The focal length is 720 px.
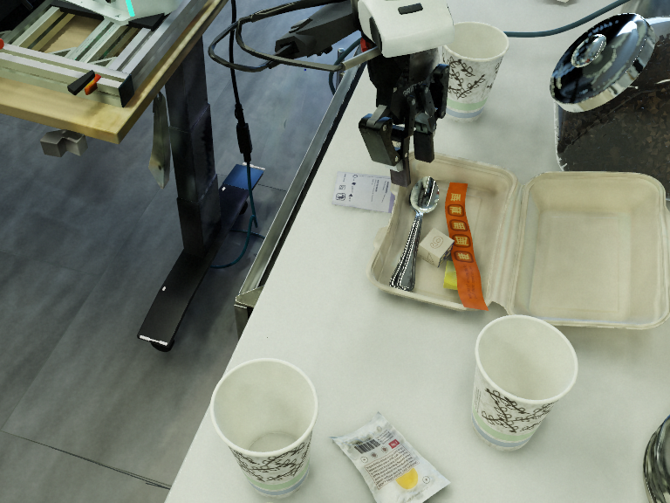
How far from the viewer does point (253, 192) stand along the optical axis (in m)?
2.118

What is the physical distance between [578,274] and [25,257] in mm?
1577

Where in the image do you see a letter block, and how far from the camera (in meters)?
(430, 246), 0.817 meters

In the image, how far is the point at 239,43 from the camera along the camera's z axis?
68.9cm

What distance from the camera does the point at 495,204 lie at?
895 millimetres

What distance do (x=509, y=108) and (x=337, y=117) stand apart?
255 mm

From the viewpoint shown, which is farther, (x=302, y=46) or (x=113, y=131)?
(x=113, y=131)

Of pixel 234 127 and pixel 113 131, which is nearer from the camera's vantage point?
pixel 113 131

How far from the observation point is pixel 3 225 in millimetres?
2001

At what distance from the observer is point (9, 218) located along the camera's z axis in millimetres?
2019

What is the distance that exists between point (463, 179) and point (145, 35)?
657mm

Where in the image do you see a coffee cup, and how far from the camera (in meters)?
(256, 422), 0.665 meters

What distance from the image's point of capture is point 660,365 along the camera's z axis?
75.9 cm

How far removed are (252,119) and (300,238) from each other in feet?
5.089

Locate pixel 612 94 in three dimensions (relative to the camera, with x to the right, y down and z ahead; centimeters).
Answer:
(31.0, -17.5, 80.3)

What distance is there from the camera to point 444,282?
790mm

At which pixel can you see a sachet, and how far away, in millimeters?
(367, 447), 679 millimeters

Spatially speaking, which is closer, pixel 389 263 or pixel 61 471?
pixel 389 263

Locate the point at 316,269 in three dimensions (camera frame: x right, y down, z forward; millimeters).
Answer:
(-22, 21, 826)

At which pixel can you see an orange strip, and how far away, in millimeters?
[468, 299], 765 millimeters

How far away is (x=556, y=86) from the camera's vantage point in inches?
34.48

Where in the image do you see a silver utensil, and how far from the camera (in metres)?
(399, 267), 0.822 metres
